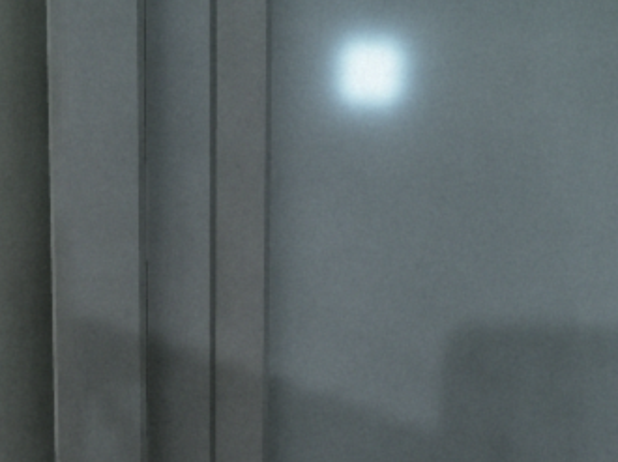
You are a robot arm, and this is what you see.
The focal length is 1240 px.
### Compute the depth of point [167, 296] in camera coordinates. A rough figure will do.
10 cm

### What distance is there between point [133, 221] and point [491, 72]? A rough figure will do.
3 cm

### Please report the distance between the lens and point [594, 358]. A rough figure will do.
11 cm

